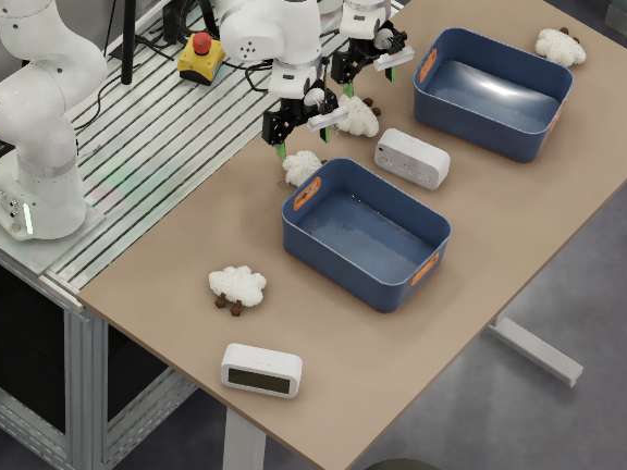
### how far is the white plush toy at (247, 286) from the white rounded box at (419, 163) in real life
Answer in metres.
Approx. 0.43 metres.

### how far is the point at (602, 46) from the blue basket at (520, 106) in real life
Answer in metres.
Approx. 0.26 metres.

### how far is the point at (491, 157) from the point at (32, 184) in real life
Answer in metres.
Approx. 0.88 metres.

### how far is the point at (563, 138) from the point at (54, 251) in real life
Answer in metres.
Approx. 1.00 metres.

### how far is the point at (402, 109) from the point at (545, 380) in real life
Answer in metres.
Approx. 0.98 metres.

